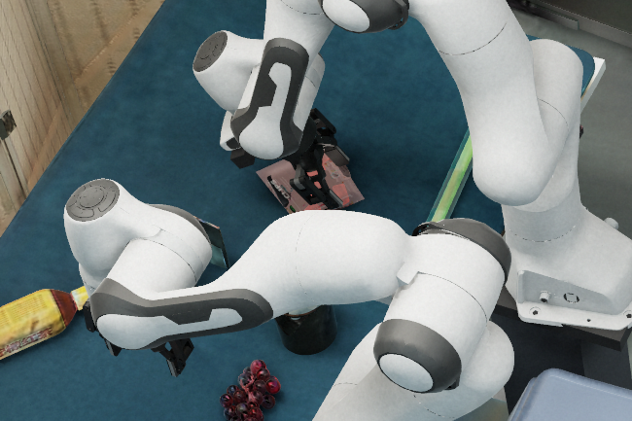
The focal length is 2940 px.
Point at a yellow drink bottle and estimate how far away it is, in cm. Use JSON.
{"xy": [44, 315], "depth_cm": 420.3}
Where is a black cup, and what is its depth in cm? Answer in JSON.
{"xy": [311, 340], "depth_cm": 414.9}
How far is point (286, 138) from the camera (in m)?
4.05
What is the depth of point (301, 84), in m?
3.98
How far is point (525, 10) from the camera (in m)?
5.58
